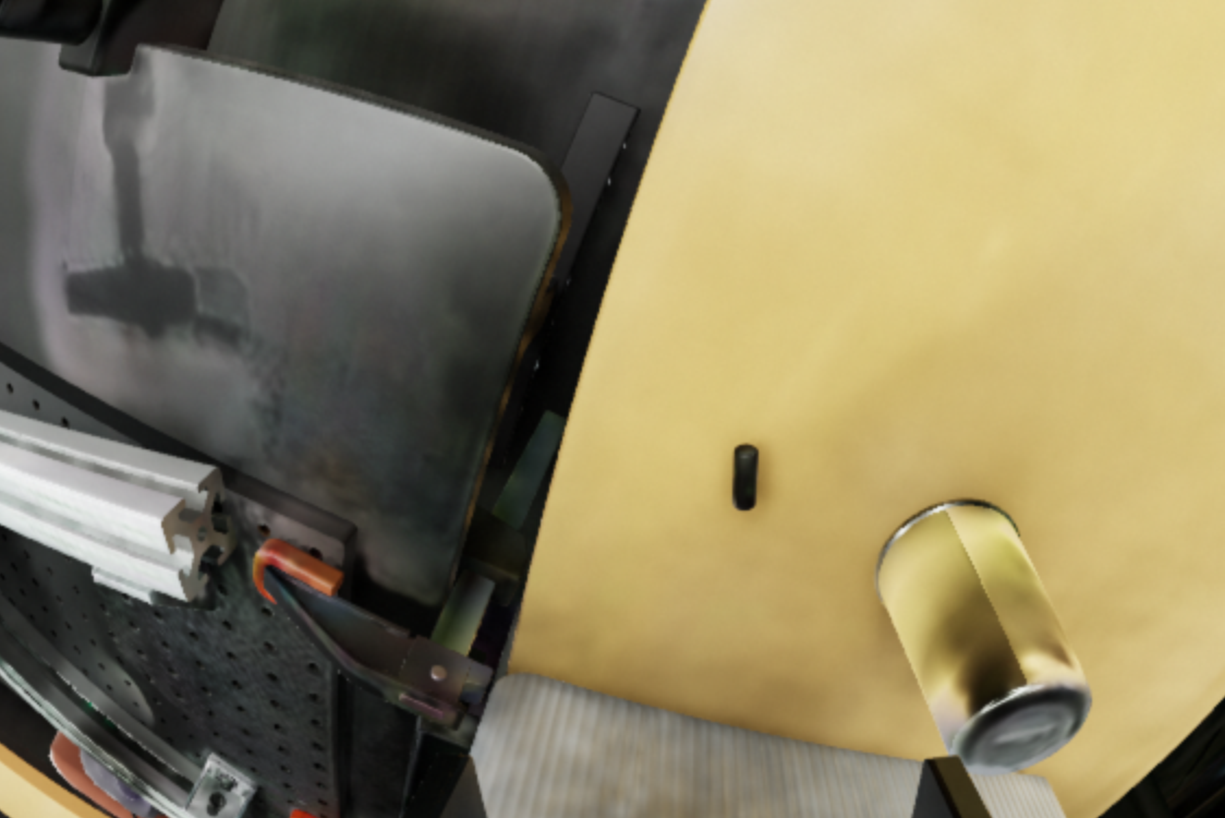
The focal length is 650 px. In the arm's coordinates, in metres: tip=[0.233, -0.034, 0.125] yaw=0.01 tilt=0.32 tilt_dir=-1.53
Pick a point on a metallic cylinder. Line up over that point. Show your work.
Metallic cylinder: pixel (984, 651)
Going straight down, the gripper lands at: (697, 461)
Error right in the picture ≈ 0.091 m
Error up in the picture ≈ -0.028 m
Picture right, in the arm's axes = (cos(yaw), sin(yaw)) = (cos(0.01), sin(0.01)) = (1.000, 0.010)
Picture up, in the arm's axes = (-sin(yaw), cos(yaw)) = (-0.010, 1.000)
Move = error right · picture right + error up · picture up = 0.091 · (1.000, 0.010) + (-0.028) · (-0.010, 1.000) = (0.091, -0.027) m
Goal = tip + move = (0.233, -0.034) + (0.091, -0.027) = (0.324, -0.061) m
Length of the move = √(0.091² + (-0.027)²) = 0.095 m
Lined up already (within 0.02 m)? 0.095 ≥ 0.02, so no
